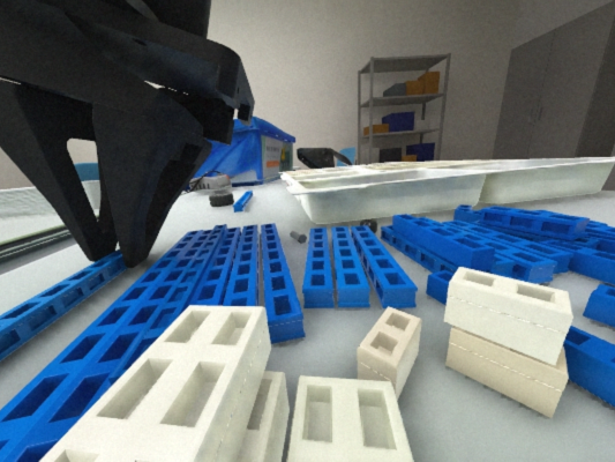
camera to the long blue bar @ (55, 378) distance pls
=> 1.7 inches.
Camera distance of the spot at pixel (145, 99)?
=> 2.7 inches.
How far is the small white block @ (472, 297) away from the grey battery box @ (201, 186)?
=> 18.2 inches.
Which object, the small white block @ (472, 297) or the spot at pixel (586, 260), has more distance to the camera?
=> The spot at pixel (586, 260).
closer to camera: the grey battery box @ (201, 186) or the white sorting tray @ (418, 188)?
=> The white sorting tray.
